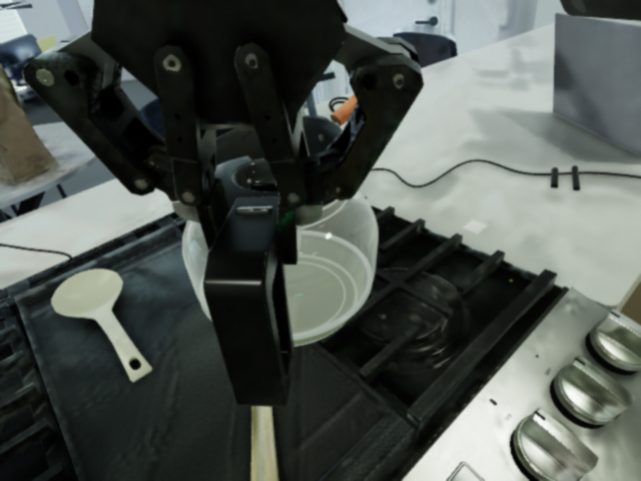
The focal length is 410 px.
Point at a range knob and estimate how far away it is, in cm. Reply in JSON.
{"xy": [577, 397], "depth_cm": 35.6}
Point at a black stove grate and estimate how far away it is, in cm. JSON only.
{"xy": [494, 262], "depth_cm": 49.7}
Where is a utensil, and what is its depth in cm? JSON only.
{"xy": [92, 303], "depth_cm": 52.7}
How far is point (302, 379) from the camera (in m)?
0.398
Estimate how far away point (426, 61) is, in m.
1.892
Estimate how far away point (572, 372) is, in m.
0.360
